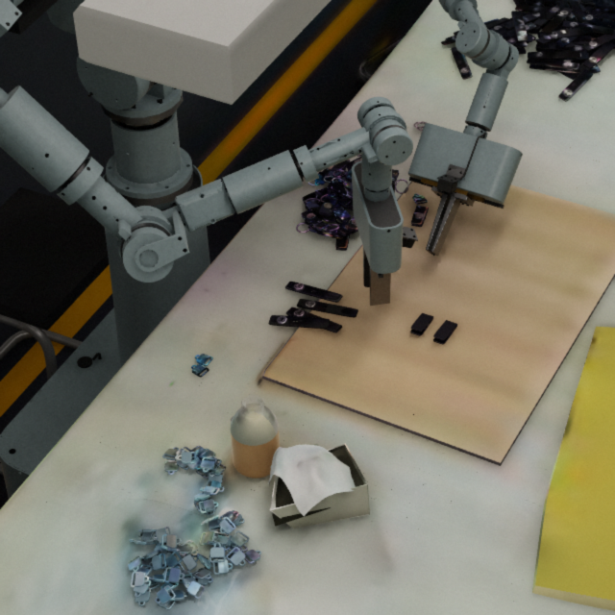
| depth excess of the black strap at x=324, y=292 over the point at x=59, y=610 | 0.42 m |
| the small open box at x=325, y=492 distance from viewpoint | 2.15 m |
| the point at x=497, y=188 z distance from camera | 2.49 m |
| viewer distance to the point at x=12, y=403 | 3.46 m |
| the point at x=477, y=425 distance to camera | 2.33 m |
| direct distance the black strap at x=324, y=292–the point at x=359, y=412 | 0.26 m |
